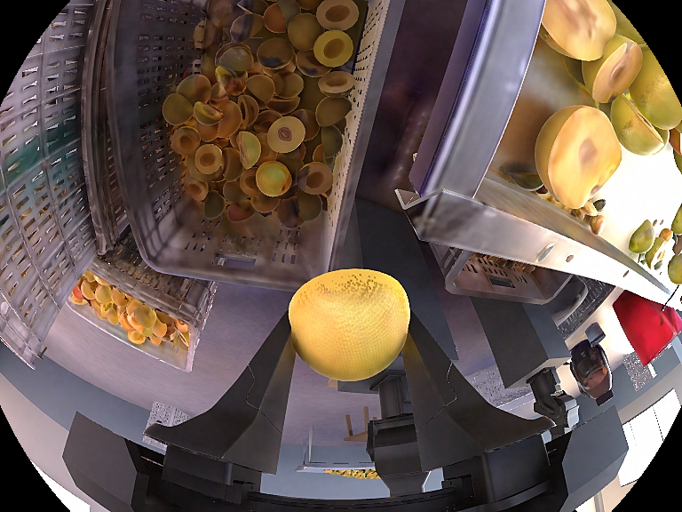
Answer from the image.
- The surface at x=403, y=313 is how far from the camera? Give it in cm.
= 9.6
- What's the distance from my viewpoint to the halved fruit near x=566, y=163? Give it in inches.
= 4.0
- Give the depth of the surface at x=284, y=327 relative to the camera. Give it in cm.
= 10.1
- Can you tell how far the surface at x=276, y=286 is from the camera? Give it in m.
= 0.415
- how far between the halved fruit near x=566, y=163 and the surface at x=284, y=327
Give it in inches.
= 6.9
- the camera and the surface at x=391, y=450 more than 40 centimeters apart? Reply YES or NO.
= NO
